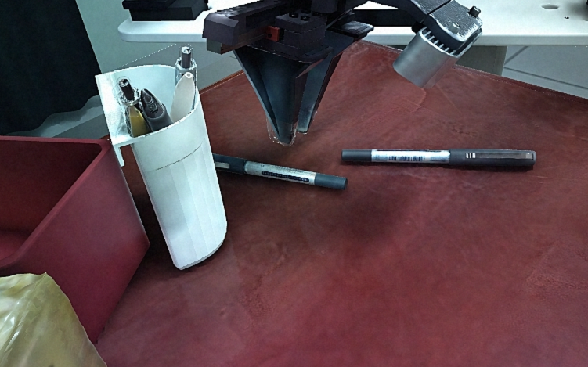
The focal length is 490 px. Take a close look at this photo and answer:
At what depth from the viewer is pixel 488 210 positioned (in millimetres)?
315

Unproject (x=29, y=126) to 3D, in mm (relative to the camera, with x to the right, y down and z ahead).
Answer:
(-951, -205, 1745)

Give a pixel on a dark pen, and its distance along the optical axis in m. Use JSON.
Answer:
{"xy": [149, 102], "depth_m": 0.217}

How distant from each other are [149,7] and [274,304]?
54.4 cm

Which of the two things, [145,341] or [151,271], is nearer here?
[145,341]

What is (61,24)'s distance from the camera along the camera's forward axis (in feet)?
5.69

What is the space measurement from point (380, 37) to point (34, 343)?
525 mm

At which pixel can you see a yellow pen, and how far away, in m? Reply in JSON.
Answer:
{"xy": [135, 122], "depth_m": 0.226}

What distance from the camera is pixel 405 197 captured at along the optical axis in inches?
13.06

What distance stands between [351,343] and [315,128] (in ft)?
0.68

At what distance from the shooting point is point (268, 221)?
12.79 inches

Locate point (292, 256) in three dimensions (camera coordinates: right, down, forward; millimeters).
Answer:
(-1, 45, 298)

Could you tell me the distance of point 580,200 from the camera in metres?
0.32

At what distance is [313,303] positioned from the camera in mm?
269

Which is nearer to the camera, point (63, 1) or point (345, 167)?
point (345, 167)

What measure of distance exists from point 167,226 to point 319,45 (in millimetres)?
130

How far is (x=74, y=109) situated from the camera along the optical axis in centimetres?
184.1

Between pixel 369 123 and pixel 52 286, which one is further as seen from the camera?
pixel 369 123

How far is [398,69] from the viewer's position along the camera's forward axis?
23.5 centimetres
